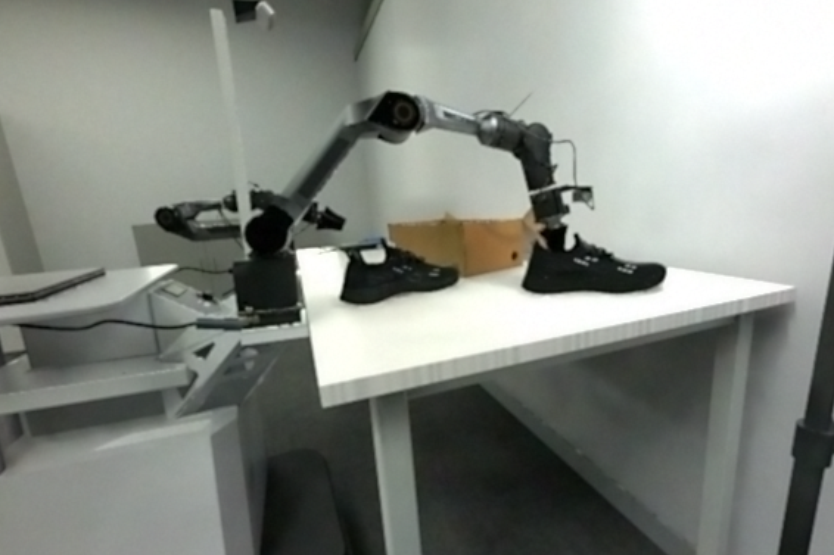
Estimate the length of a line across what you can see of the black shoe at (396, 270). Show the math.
Physical size ≈ 10.7 cm
Endpoints: (390, 241), (401, 294)
Size in pixels = √((401 - 390)² + (294 - 241)²) = 54 px
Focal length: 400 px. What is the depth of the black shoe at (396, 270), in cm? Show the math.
Distance from the camera = focal length · physical size / size in pixels = 400 · 10.7 / 54 = 79.3 cm
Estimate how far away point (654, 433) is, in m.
1.058
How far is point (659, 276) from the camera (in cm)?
71.9
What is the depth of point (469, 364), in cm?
47.9
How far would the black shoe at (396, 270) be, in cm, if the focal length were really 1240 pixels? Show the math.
Distance from the camera = focal length · physical size / size in pixels = 1240 · 10.7 / 54 = 245.7 cm
